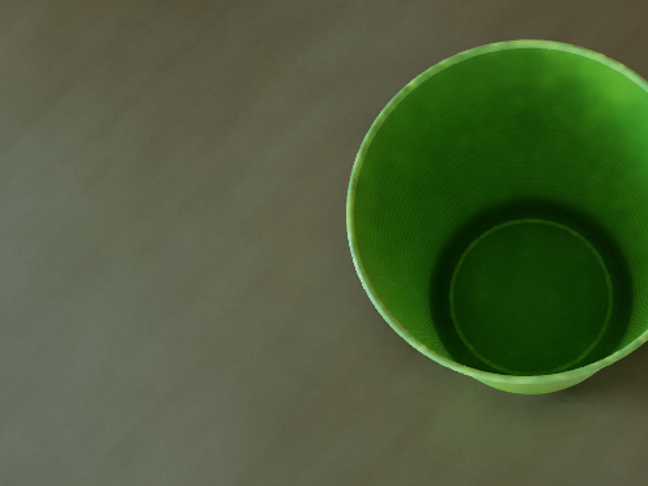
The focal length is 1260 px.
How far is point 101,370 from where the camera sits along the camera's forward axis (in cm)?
35.6

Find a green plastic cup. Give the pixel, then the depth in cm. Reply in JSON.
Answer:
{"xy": [518, 200], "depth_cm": 34.5}

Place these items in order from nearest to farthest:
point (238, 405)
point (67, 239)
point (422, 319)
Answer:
point (422, 319), point (238, 405), point (67, 239)

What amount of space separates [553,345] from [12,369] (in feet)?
0.499

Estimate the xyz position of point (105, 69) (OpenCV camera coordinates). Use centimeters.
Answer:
(-6.6, -5.2, 38.2)

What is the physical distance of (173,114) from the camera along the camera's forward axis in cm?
37.4

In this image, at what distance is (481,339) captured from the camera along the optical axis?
1.108 ft

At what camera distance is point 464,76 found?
28.3cm

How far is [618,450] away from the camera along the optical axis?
12.80 inches

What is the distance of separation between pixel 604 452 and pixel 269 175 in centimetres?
12.2

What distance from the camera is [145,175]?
37.0cm

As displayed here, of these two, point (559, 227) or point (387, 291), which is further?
point (559, 227)

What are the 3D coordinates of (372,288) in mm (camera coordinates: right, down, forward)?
(11, 10, 270)

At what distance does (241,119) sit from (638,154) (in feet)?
0.414

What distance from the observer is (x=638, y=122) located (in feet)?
0.920

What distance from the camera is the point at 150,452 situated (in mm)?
347

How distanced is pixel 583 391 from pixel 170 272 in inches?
4.74

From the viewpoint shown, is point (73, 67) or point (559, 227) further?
point (73, 67)
